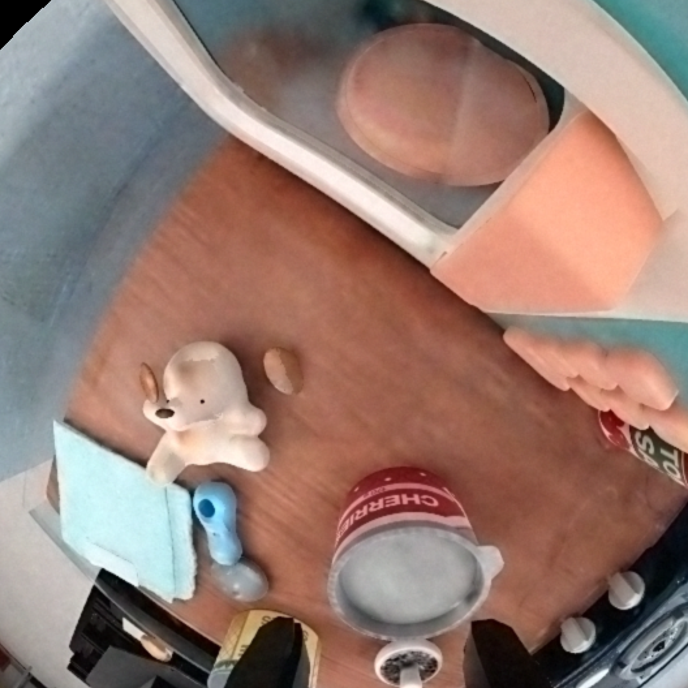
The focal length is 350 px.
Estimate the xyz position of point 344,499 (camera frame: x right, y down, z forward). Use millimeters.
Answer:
(-1, 78, 166)

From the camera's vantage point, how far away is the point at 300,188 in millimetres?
158

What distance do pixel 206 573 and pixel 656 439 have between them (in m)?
0.260

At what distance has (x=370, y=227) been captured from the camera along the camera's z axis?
0.157 meters

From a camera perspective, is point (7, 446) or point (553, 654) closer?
point (553, 654)

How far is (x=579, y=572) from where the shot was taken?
0.524 ft

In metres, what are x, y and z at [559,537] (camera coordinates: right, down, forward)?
(0.128, 0.113, 0.159)

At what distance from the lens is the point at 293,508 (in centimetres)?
17.1

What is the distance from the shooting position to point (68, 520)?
17.9cm

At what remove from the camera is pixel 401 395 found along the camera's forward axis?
0.161 meters

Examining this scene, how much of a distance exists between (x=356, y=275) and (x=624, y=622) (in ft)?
0.916

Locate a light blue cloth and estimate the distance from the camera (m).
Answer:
(107, 491), 0.172 m

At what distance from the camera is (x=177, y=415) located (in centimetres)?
12.8

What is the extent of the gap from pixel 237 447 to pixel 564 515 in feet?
0.600

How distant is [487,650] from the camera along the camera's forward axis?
0.208 feet

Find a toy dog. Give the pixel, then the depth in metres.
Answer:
(200,386), 0.135 metres

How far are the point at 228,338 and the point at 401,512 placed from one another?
0.112 meters

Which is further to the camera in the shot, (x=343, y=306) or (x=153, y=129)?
(x=153, y=129)

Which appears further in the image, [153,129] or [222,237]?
[153,129]
